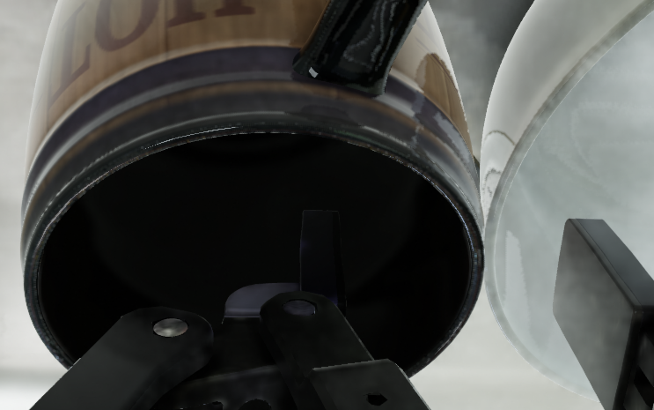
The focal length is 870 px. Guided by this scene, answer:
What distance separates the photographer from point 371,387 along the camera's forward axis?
99 millimetres

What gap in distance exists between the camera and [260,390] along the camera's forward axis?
12.1cm

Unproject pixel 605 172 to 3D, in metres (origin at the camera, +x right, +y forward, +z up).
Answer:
(0.090, 0.287, 0.010)

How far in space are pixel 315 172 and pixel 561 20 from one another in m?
0.08

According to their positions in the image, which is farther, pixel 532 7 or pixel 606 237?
pixel 532 7

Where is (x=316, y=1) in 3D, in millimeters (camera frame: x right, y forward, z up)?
(-2, 155, 36)

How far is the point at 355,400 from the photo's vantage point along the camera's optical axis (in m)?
0.10

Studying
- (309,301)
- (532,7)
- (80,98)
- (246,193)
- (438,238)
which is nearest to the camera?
(309,301)

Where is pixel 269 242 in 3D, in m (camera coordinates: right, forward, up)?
(-0.016, 0.235, -0.010)

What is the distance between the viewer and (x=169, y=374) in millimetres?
111

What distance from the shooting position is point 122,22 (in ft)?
0.51

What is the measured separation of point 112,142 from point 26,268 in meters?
0.03

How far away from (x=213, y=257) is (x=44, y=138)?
8.1cm

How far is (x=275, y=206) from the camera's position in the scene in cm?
24.4

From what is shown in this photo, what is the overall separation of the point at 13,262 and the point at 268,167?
0.10m

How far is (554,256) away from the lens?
0.939 ft

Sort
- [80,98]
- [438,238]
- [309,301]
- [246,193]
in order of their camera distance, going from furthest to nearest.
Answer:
[246,193]
[438,238]
[80,98]
[309,301]

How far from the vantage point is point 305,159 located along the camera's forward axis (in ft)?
0.83

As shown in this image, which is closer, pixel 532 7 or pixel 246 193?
pixel 532 7

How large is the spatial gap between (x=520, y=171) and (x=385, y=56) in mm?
146

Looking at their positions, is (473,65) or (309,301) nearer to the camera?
(309,301)

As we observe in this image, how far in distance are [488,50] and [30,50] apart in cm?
13.1

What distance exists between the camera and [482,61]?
10.24 inches
